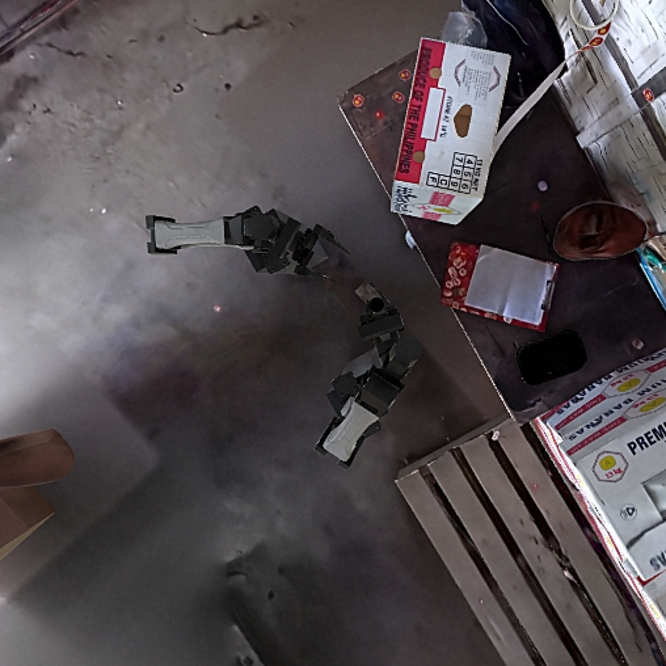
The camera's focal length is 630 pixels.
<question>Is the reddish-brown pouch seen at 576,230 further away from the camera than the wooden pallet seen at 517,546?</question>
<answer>No.</answer>
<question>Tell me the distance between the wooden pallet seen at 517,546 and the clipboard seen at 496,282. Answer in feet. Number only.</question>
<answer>3.8</answer>
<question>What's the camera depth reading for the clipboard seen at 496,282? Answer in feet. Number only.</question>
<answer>6.4</answer>
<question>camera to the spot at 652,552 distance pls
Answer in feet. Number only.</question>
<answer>4.9</answer>
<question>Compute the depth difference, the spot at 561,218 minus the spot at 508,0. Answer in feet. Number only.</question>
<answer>0.9</answer>
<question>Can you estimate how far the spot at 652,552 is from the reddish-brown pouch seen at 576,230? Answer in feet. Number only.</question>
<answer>2.9</answer>
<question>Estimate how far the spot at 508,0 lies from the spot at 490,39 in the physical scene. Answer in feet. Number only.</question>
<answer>0.4</answer>
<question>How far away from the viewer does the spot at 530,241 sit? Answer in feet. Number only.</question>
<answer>6.4</answer>
